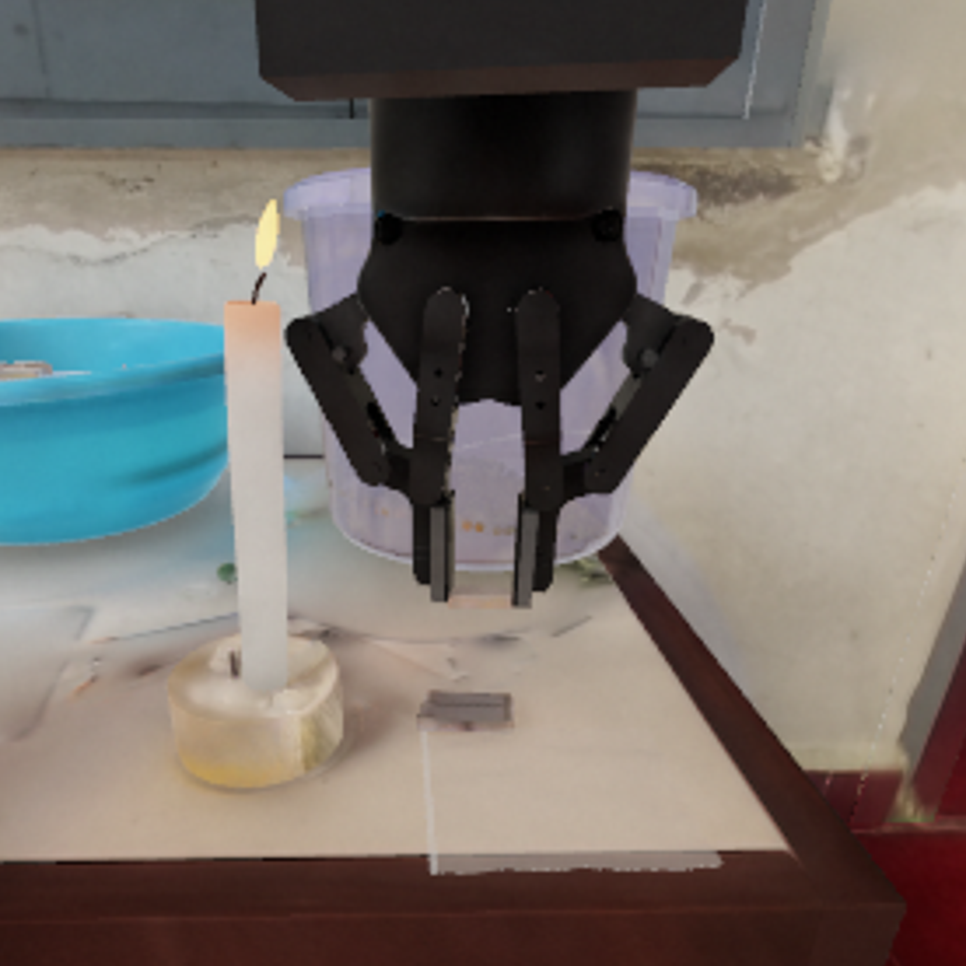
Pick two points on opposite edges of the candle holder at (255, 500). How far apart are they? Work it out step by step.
True span ≈ 13.9 cm
Edges: (255, 291), (255, 787)
Apparent span = 787 - 291 = 496 px
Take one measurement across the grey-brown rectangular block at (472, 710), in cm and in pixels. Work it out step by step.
True span ≈ 3.2 cm
Edges: (420, 710), (514, 710)
Apparent span = 514 - 420 = 94 px
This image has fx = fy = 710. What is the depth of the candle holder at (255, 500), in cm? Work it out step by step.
Distance from the camera = focal length · true span / apparent span = 710 · 13.9 / 496 = 19.9 cm
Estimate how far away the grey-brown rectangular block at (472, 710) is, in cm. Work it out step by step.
Distance from the camera = focal length · true span / apparent span = 710 · 3.2 / 94 = 24.2 cm
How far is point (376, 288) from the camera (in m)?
0.216
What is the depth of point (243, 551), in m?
0.204
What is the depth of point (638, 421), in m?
0.218
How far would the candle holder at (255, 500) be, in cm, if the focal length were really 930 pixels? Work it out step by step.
Distance from the camera = focal length · true span / apparent span = 930 · 13.9 / 496 = 26.1 cm
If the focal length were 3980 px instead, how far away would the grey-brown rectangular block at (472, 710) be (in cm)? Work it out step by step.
Distance from the camera = focal length · true span / apparent span = 3980 · 3.2 / 94 = 135.5 cm
